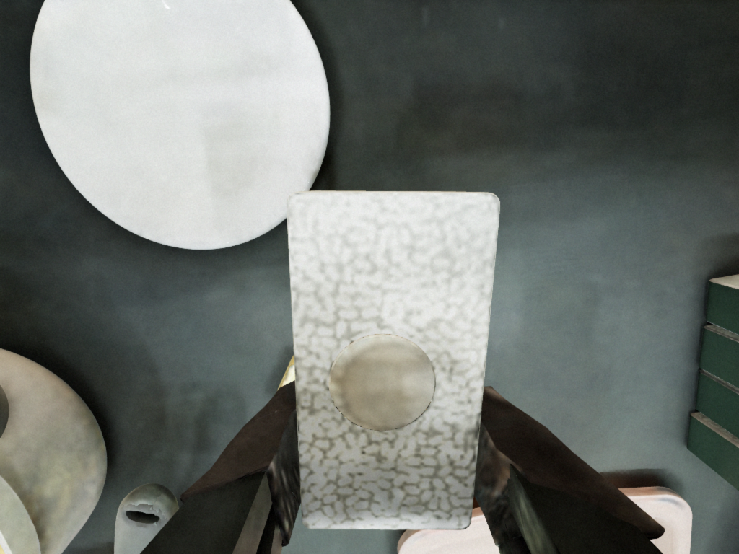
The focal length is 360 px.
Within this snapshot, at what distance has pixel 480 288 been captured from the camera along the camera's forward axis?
6.4cm

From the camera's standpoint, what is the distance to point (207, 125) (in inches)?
5.14

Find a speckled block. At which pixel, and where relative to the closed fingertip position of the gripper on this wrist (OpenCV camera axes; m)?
[411,458], offset (0.005, 0.003, -0.021)

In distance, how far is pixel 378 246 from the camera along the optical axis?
0.062 meters

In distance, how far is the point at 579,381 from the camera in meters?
0.168

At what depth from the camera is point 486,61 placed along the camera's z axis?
0.132 metres

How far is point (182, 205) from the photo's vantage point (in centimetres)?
13.5

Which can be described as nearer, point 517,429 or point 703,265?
point 517,429

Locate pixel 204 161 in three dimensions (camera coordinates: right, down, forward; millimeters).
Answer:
(-62, -43, 134)

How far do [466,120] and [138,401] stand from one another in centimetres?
18.6

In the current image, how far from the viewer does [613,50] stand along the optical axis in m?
0.133

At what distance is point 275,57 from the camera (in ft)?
0.404

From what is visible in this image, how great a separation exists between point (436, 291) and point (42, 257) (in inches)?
6.47

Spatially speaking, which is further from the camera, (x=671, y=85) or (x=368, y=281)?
(x=671, y=85)

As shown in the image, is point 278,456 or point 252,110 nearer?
point 278,456

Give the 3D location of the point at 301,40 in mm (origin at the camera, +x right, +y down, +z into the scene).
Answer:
(-22, -78, 117)

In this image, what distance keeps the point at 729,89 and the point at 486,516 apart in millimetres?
179

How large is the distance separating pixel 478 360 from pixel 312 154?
9.3 cm
